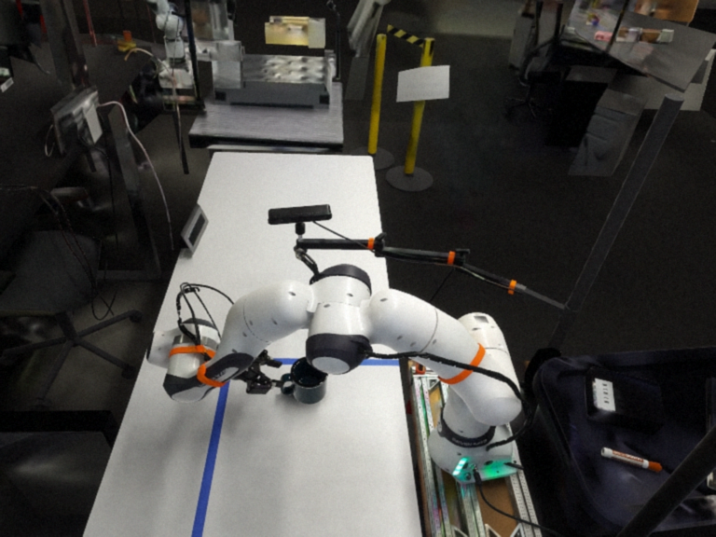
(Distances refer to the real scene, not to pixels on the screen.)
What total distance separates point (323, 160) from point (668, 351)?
164.6 cm

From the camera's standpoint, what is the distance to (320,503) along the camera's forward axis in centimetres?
119.8

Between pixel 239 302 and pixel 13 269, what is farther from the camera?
pixel 13 269

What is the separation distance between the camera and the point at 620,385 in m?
1.157

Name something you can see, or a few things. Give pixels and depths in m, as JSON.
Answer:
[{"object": "black box", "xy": [622, 400], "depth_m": 1.129}, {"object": "white marker", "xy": [636, 461], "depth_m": 1.071}, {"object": "office chair", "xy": [43, 281], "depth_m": 1.935}]

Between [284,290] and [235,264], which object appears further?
[235,264]

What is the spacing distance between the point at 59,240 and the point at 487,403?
1954mm

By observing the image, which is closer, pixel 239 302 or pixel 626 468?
pixel 239 302

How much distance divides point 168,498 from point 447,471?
2.191ft

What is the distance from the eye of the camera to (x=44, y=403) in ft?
7.020

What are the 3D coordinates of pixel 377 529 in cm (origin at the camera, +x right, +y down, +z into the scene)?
(4.4, 60.5, 116.3)

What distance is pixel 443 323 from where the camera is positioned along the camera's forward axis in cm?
92.5

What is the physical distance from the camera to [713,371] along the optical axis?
1267 mm

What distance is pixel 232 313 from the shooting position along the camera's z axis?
975 mm

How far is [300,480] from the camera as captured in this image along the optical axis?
4.060ft

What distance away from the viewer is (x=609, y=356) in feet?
4.108

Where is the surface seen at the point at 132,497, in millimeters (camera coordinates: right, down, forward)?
(-533, 542, 1185)

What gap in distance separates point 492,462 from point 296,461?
48.5cm
